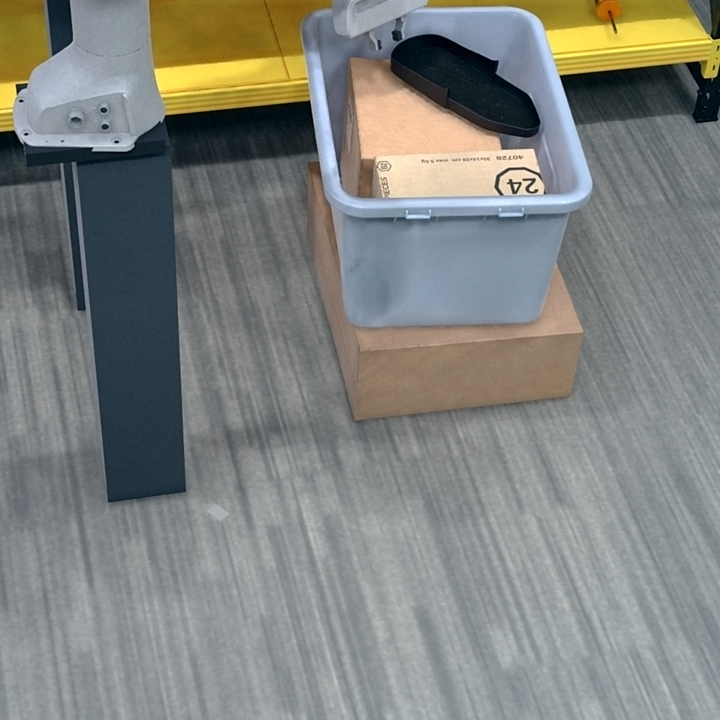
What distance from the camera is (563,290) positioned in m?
3.358

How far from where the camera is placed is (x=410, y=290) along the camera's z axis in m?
3.175

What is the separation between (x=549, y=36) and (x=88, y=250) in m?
1.476

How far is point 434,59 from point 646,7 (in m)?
0.766

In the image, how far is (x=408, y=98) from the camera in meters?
3.318

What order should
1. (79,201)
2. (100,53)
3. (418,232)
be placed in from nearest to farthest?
1. (100,53)
2. (79,201)
3. (418,232)

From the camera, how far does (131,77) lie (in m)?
2.563

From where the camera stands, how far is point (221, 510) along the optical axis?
10.440ft

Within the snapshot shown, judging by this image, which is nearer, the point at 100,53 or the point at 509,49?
the point at 100,53

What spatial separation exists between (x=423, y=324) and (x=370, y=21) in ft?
1.812

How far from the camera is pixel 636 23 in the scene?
3905 mm

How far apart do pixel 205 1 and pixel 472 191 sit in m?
1.093

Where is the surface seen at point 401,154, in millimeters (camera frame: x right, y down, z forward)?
(75, -368, 3198)

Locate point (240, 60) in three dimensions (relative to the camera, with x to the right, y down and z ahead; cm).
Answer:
(-25.2, -63.0, 375.1)

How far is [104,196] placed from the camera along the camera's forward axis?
105.73 inches

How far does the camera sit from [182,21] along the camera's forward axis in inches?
151.18

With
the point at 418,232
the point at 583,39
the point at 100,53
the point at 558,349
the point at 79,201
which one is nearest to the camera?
the point at 100,53

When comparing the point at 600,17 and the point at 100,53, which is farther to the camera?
the point at 600,17

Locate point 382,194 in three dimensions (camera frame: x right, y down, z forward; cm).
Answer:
(3.8, -28.4, 306.8)

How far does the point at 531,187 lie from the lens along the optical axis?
3094 millimetres

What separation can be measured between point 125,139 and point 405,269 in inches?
27.29

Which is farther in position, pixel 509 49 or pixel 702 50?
pixel 702 50

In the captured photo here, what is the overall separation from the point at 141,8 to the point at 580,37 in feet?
5.184
